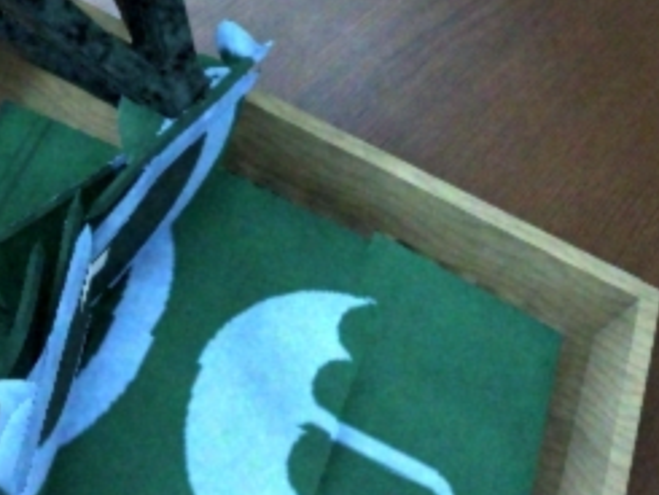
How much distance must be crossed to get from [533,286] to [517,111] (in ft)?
0.334

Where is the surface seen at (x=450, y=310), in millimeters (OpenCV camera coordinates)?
(44, 23, 372)

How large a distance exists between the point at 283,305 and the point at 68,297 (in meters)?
0.094

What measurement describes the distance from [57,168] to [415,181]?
0.130 meters

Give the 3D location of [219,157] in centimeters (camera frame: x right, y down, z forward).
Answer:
(-3.8, -3.1, 34.9)

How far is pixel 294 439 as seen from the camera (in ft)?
1.063

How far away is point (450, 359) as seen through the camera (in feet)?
1.192

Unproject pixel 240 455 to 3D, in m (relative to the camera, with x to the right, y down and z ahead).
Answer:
(-0.027, 0.064, 0.319)

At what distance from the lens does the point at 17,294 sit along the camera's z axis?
1.022ft

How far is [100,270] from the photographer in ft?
1.041

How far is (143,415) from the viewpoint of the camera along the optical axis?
1.039 ft

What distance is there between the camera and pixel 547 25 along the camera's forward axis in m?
0.501

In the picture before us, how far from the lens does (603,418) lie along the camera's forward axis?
1.199 ft

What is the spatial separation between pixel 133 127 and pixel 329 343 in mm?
98

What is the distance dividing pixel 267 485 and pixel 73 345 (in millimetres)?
73

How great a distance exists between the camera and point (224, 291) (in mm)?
346

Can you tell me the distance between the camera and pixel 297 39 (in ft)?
1.468

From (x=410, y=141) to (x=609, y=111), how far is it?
4.33 inches
